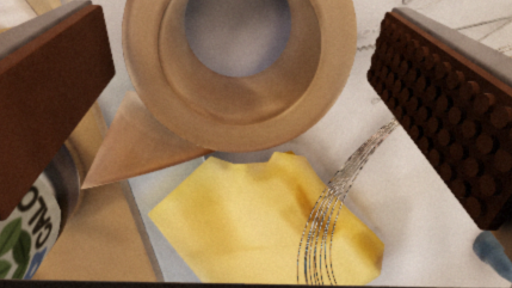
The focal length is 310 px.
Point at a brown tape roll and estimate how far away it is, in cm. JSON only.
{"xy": [140, 135], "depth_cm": 11.7}
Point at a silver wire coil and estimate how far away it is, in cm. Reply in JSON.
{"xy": [382, 132], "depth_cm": 13.2}
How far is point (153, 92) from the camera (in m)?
0.089
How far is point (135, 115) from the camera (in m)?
0.124
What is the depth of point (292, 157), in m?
0.141
